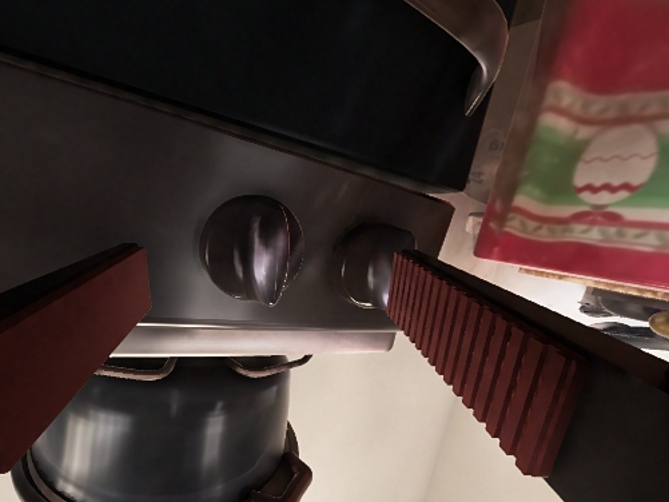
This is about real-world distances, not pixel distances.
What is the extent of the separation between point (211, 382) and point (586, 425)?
8.50 inches

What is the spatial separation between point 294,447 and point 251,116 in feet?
0.98

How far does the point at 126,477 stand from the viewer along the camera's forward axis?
0.594 feet

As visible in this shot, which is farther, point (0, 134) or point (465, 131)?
point (465, 131)

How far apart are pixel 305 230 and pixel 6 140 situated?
0.12m

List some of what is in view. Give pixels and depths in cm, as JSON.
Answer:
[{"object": "dark burner grate", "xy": [171, 359], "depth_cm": 21.4}]

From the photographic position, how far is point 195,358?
238mm

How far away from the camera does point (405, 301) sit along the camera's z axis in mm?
107

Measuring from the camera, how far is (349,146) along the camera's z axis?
6.84 inches

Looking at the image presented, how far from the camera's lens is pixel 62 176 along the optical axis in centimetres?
10.6

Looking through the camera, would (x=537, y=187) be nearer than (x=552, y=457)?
No

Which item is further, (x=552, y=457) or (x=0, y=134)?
(x=0, y=134)

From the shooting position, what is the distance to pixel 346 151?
17.4 cm

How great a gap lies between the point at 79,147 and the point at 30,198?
0.94 inches

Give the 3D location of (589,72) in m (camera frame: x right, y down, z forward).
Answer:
(0.342, -0.240, 0.604)

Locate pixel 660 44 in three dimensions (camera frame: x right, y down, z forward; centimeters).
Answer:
(38.7, -24.5, 55.3)

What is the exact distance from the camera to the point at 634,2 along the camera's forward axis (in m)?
0.58

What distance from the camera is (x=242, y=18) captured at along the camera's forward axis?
139mm
